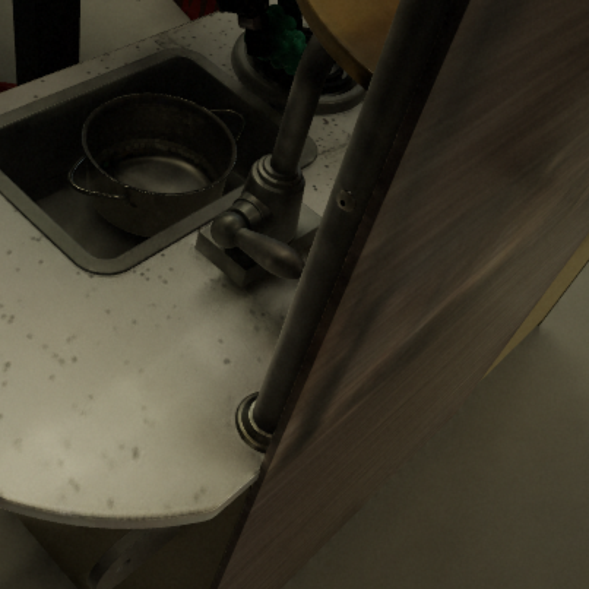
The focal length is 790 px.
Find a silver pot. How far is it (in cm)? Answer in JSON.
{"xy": [189, 165], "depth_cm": 73.8}
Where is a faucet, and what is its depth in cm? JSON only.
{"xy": [294, 129], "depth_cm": 50.9}
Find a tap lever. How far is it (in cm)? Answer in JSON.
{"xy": [279, 262], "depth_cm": 51.2}
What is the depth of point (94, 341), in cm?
51.8
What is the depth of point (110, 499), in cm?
45.2
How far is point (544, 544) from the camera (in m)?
1.136
